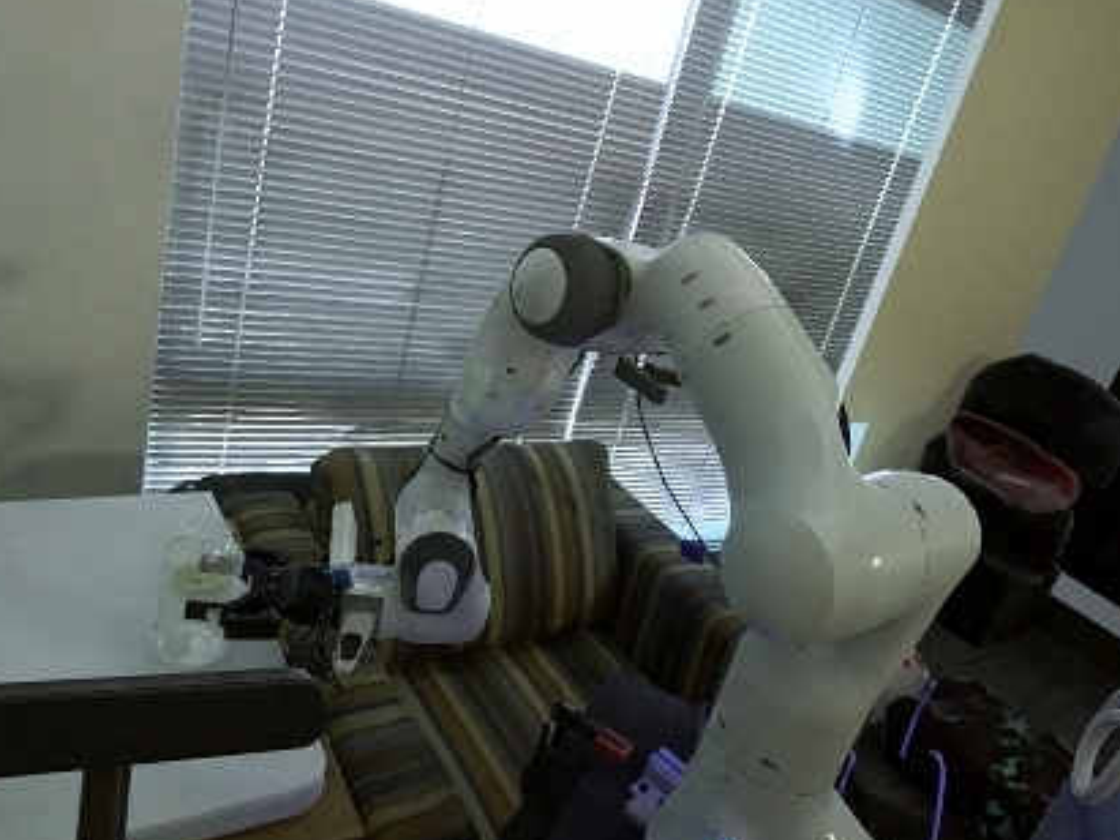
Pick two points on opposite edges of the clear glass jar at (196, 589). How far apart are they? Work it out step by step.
Actual size ≈ 17.7 cm
Edges: (188, 668), (205, 512)
Size in the image = √((205 − 188)² + (668 − 512)²) = 157 px
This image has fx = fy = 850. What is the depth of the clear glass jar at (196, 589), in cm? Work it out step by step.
Depth = focal length × actual size ÷ size in the image = 850 × 17.7 ÷ 157 = 95.8 cm
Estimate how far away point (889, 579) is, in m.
0.575
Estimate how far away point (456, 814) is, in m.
0.965
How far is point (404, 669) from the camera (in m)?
1.398
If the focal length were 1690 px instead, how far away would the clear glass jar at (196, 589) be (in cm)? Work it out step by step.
Depth = focal length × actual size ÷ size in the image = 1690 × 17.7 ÷ 157 = 190.5 cm
